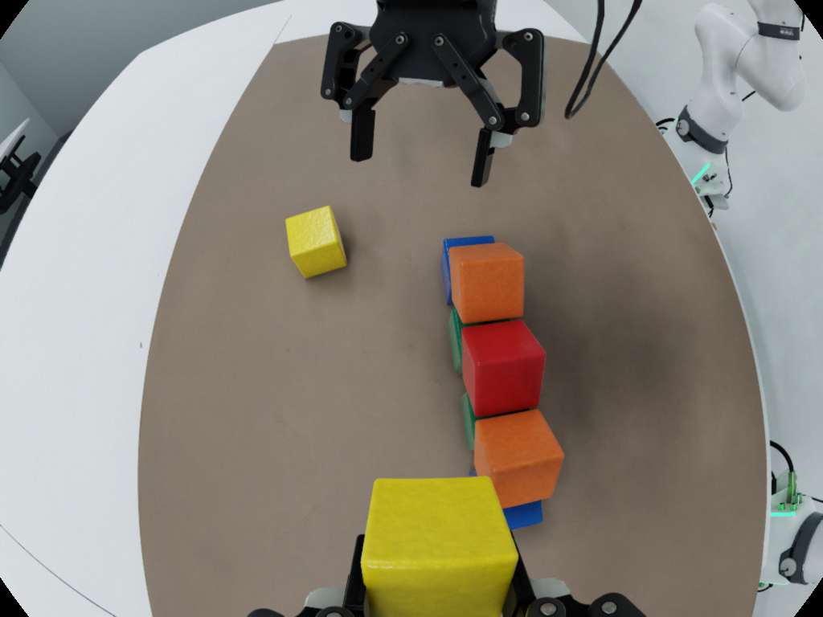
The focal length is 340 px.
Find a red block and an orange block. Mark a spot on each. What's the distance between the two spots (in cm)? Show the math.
Red block: at (512, 386), depth ≈ 21.7 cm
Orange block: at (477, 279), depth ≈ 23.7 cm
Offset across the image ≈ 7.6 cm
Depth offset = 23.7 - 21.7 = 2.0 cm
Total distance = √(offset across the image² + depth offset²) = √(7.6² + 2.0²) = 7.9 cm
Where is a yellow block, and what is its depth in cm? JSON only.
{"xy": [431, 520], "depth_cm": 10.0}
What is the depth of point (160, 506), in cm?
25.5
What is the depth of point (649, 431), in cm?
27.8
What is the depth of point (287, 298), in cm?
34.3
